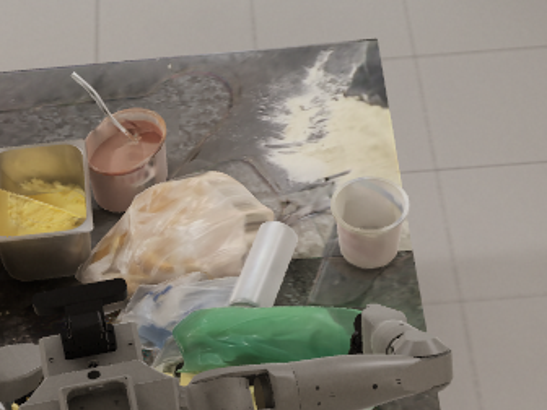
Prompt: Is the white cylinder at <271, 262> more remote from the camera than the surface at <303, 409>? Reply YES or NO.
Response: YES

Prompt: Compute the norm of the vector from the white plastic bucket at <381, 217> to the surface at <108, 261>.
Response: 0.71 metres

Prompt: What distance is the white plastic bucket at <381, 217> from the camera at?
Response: 4.09 metres

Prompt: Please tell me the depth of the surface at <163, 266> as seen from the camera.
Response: 3.93 metres

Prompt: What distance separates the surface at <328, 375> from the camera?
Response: 2.96 metres

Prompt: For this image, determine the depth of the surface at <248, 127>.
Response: 4.40 metres

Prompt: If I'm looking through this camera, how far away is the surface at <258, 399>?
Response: 2.98 metres

